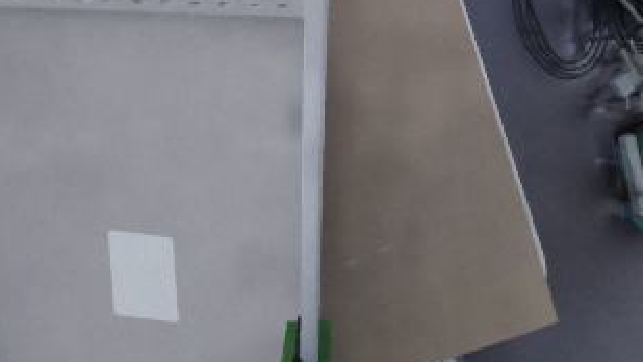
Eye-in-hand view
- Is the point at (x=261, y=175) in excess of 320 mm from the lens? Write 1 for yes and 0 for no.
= 0
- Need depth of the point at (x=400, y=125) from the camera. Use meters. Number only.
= 0.202
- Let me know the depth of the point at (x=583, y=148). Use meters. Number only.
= 1.032
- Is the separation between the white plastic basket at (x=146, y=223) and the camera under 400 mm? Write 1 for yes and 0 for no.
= 1
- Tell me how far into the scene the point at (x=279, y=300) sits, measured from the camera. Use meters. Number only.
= 0.197
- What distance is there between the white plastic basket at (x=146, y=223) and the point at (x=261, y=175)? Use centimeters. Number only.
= 6.7
